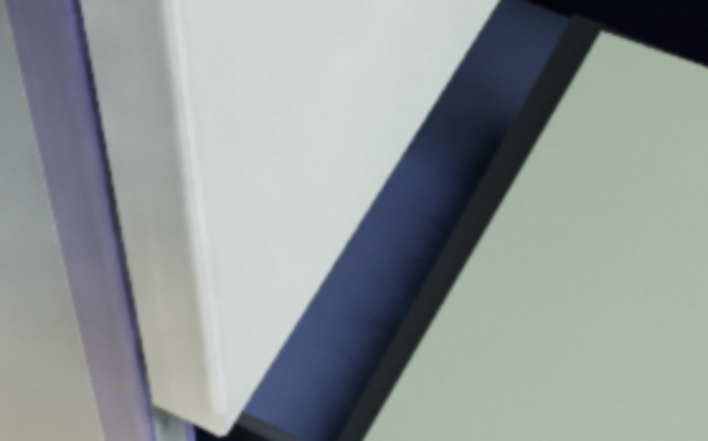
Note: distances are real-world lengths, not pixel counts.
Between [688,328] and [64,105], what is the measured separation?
35.2 centimetres

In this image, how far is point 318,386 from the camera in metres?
0.753

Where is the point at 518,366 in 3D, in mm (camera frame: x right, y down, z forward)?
(50, 44, 661)

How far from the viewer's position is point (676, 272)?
670mm

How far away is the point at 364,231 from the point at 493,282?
12.1 cm

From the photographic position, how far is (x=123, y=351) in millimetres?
413

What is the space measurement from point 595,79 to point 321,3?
344 mm

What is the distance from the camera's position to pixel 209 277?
0.373 meters

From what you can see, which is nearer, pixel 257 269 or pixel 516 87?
pixel 257 269

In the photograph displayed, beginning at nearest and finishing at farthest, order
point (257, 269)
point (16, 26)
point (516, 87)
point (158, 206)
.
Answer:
point (16, 26) < point (158, 206) < point (257, 269) < point (516, 87)

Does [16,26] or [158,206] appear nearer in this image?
[16,26]

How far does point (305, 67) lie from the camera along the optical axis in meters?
0.374

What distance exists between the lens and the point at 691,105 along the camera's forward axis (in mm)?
695

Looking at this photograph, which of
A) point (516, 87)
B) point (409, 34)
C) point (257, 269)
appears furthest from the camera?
point (516, 87)

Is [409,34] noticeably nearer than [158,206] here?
No

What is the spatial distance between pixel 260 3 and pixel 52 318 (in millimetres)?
104

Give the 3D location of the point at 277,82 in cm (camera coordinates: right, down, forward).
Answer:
(-1.3, -2.3, 36.4)

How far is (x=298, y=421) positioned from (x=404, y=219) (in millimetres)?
91

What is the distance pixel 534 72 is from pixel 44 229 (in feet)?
1.500

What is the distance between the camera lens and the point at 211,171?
0.352 meters

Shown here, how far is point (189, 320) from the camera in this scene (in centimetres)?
38.9

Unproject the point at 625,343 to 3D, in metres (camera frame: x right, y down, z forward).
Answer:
(0.082, 0.037, 0.661)

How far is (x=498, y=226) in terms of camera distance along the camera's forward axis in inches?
26.83
